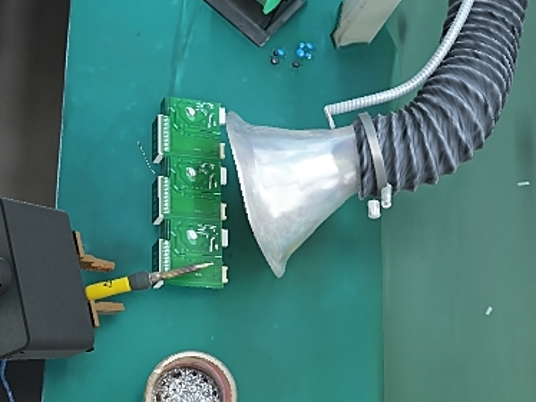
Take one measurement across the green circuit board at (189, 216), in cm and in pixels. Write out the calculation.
Physical size ≈ 21.1 cm
Edge pixels: (189, 98), (189, 287)
Apparent size = 287 - 98 = 189 px
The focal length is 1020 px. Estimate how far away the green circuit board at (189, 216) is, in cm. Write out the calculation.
Depth = focal length × physical size / apparent size = 1020 × 21.1 / 189 = 113.9 cm
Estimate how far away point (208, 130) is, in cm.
110.2
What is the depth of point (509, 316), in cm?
115.3
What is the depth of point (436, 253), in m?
1.16
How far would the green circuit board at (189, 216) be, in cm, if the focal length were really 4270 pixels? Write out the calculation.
Depth = focal length × physical size / apparent size = 4270 × 21.1 / 189 = 476.7 cm
